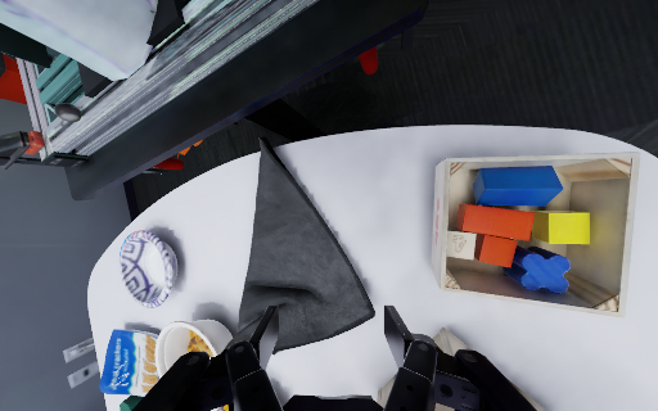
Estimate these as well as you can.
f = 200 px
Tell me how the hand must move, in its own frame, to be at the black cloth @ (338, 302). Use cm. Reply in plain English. In gripper coordinates, the offset from the fingertips to the black cloth @ (338, 302) is 1.2cm right, 6.5cm down and 12.7cm forward.
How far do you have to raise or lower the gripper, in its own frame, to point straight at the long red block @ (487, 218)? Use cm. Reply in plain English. For the arm to point straight at the long red block @ (487, 218), its up/down shift in the gripper's own frame is 6.0cm up.
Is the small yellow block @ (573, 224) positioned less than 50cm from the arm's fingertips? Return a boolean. True
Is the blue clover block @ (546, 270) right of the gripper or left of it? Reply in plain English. Aligning the TCP with the blue clover block @ (546, 270) requires a shift to the right.
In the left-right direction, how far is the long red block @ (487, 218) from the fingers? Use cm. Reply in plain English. The horizontal offset in the image from the tool tip to the long red block @ (487, 218) is 16.3cm right.
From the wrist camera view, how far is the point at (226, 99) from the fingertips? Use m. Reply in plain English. The straight-line distance between the gripper tips and the point at (226, 99) is 0.248m.
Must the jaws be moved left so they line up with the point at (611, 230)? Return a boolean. False
